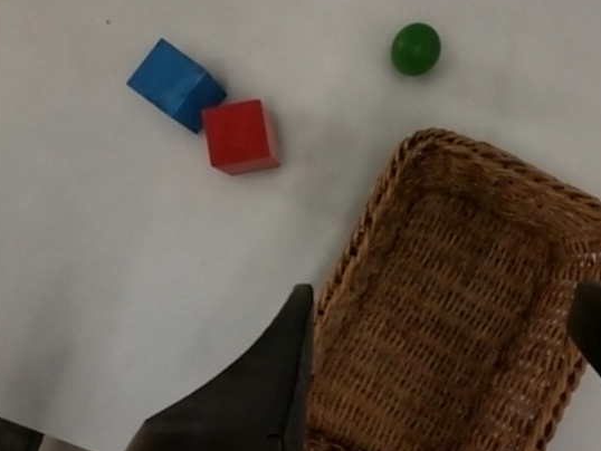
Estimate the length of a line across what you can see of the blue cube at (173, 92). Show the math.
True size ≈ 4.9 cm
Edge pixels: (160, 110), (196, 62)
Size in pixels = √((196 - 160)² + (110 - 62)²) = 60 px
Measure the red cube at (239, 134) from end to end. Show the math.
True size ≈ 6.1 cm
Edge pixels: (234, 103), (247, 172)
Size in pixels = √((247 - 234)² + (172 - 103)²) = 70 px
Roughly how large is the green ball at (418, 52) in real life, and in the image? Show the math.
True size ≈ 4.2 cm
Edge pixels: (398, 32), (433, 67)
Size in pixels = √((433 - 398)² + (67 - 32)²) = 49 px
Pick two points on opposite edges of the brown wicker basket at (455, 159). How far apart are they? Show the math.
True size ≈ 18.8 cm
Edge pixels: (320, 293), (562, 417)
Size in pixels = √((562 - 320)² + (417 - 293)²) = 272 px
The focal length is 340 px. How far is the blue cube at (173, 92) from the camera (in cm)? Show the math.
Depth = focal length × true size / size in pixels = 340 × 4.9 / 60 = 27.8 cm
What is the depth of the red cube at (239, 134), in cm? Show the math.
Depth = focal length × true size / size in pixels = 340 × 6.1 / 70 = 29.6 cm
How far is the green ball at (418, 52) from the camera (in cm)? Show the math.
Depth = focal length × true size / size in pixels = 340 × 4.2 / 49 = 29.1 cm
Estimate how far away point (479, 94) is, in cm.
32.3
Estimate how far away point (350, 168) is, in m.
0.323
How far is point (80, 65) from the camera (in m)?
0.342
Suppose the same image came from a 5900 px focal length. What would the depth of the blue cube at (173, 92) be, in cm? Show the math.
Depth = focal length × true size / size in pixels = 5900 × 4.9 / 60 = 481.8 cm
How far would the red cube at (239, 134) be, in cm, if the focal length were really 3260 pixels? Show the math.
Depth = focal length × true size / size in pixels = 3260 × 6.1 / 70 = 284.1 cm
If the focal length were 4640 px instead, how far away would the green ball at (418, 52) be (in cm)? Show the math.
Depth = focal length × true size / size in pixels = 4640 × 4.2 / 49 = 397.7 cm
